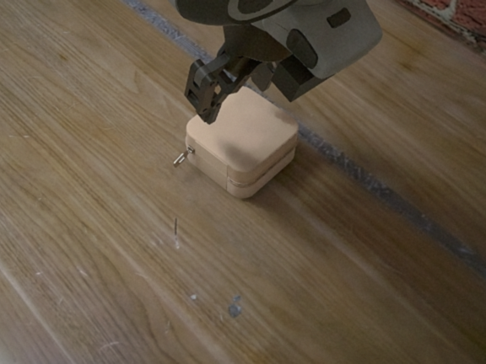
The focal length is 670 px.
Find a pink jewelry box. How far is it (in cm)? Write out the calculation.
Location: (255, 128)
Opposite edges: (192, 118), (287, 164)
Apparent span = √((287 − 192)² + (164 − 118)²) = 106 px
True span ≈ 11.8 cm
Distance from the camera = focal length × true span ÷ apparent span = 670 × 11.8 ÷ 106 = 74.6 cm
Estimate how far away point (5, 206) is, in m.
0.739
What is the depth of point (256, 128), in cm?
72.7
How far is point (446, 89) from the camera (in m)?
0.822
